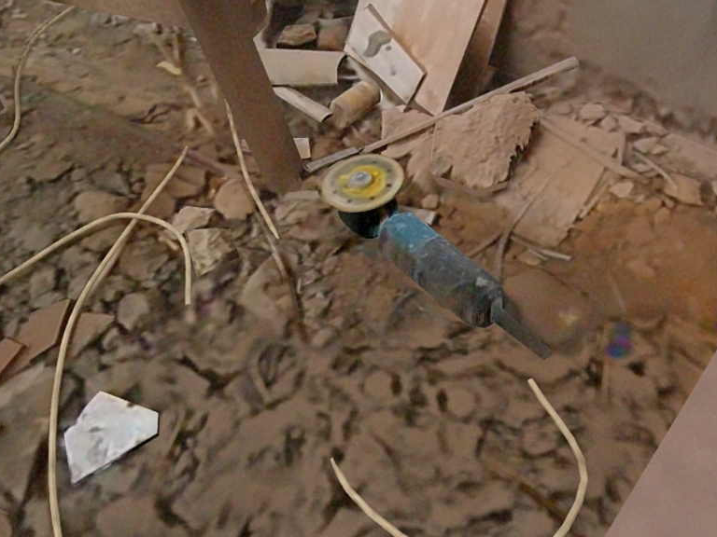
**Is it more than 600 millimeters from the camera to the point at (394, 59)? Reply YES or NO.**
YES.

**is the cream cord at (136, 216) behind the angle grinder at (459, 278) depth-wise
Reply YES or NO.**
YES.

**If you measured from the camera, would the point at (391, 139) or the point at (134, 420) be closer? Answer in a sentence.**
Checking the point at (391, 139) against the point at (134, 420), the one with less depth is the point at (134, 420).

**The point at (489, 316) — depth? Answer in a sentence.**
Along the camera's viewing axis, the point at (489, 316) is 692 millimeters out.

